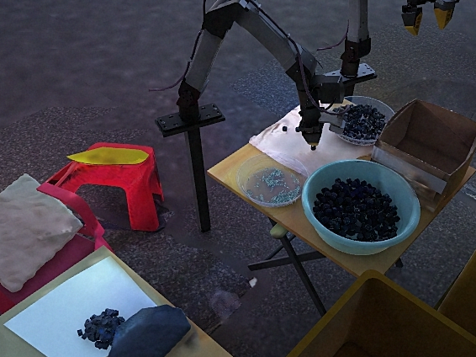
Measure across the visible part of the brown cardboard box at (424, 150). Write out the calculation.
True span ≈ 26.5 cm
Edge pixels: (382, 128), (465, 173)
Apparent span = √((465 − 382)² + (173 − 128)²) = 94 px
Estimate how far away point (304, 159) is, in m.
1.413
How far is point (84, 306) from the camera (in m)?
1.107
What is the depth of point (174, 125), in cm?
143.1
